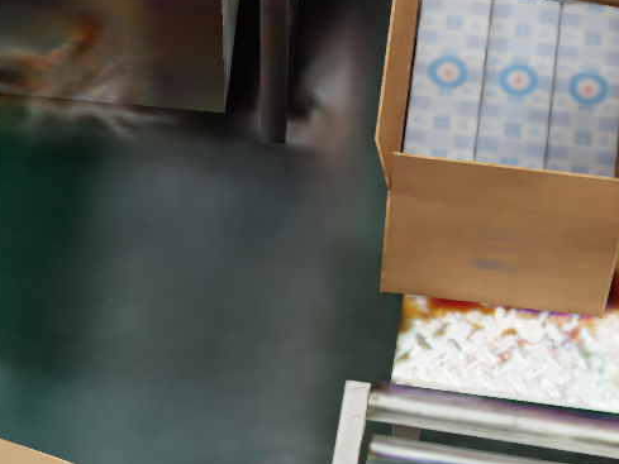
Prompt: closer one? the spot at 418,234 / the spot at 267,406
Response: The spot at 418,234.

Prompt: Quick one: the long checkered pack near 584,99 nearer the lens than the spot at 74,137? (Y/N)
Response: Y.

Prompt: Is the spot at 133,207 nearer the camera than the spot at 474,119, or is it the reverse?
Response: The spot at 474,119.

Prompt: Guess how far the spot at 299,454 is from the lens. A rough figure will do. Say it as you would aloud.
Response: Four hundred sixty-eight centimetres.

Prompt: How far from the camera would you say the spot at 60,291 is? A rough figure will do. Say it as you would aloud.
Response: Four hundred seventy-seven centimetres.

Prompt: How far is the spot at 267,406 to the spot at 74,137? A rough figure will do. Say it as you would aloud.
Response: Fifty centimetres.

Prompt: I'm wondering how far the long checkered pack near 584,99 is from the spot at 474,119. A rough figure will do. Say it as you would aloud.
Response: Fourteen centimetres.

